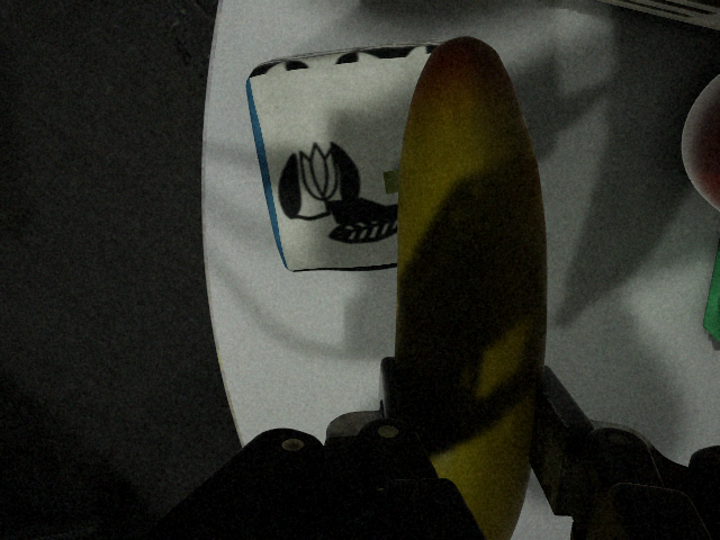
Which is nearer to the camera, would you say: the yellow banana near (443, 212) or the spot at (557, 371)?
The yellow banana near (443, 212)
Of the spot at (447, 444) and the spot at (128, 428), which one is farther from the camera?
The spot at (128, 428)
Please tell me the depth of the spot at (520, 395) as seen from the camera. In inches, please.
5.9 in
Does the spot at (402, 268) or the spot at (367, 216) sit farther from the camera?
The spot at (367, 216)
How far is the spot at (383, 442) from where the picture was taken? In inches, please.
4.6 in
